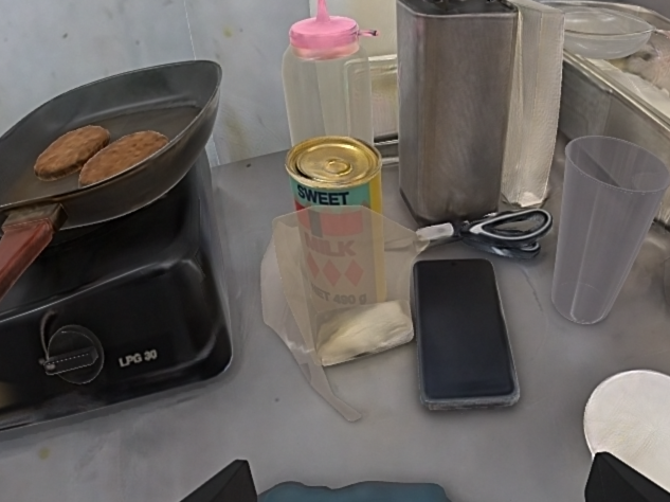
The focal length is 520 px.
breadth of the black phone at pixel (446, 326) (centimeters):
8
